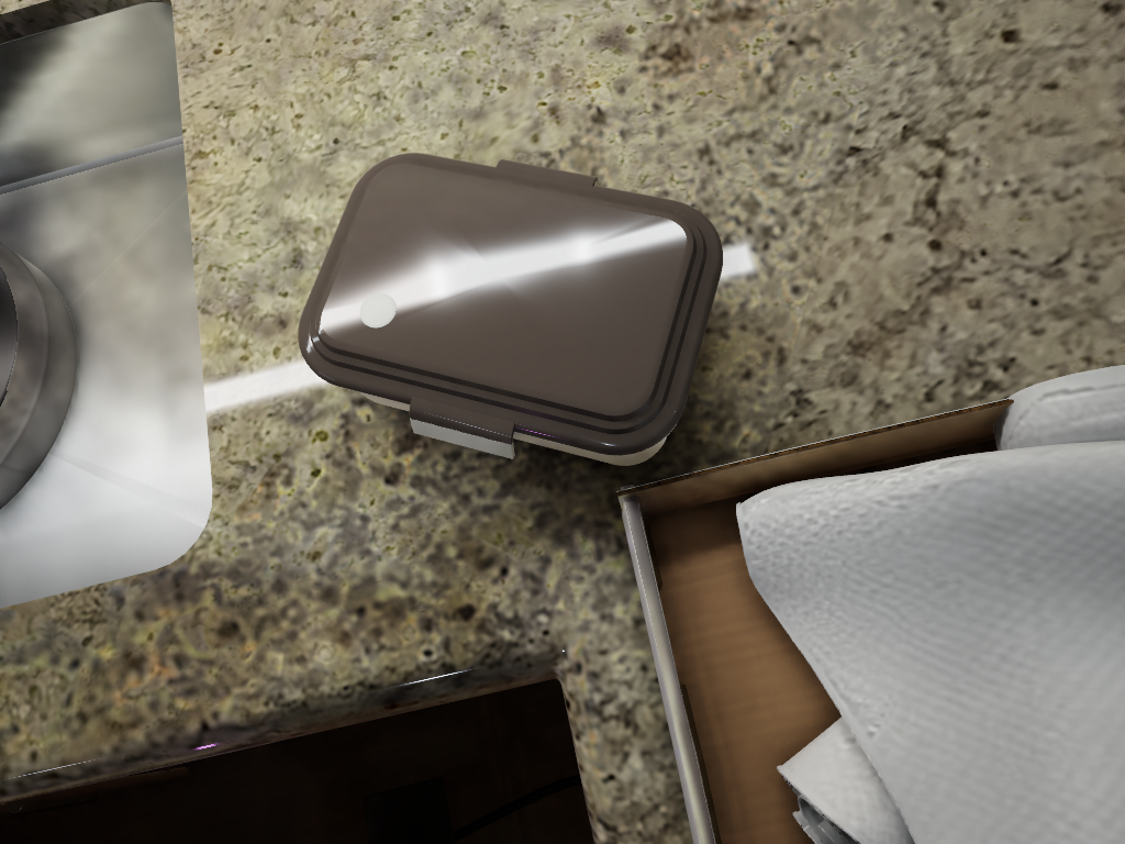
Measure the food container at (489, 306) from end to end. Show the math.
Actual span ≈ 18.1 cm
Endpoints: (325, 255), (698, 357)
Span in the image = √((698 - 325)² + (357 - 255)²) = 387 px
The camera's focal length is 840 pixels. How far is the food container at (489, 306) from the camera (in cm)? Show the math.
Depth = focal length × actual span / span in the image = 840 × 18.1 / 387 = 39.3 cm
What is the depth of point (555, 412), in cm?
35.7
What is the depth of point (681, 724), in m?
0.342
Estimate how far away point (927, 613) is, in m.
0.341
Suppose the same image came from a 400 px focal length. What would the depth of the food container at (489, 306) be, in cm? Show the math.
Depth = focal length × actual span / span in the image = 400 × 18.1 / 387 = 18.7 cm
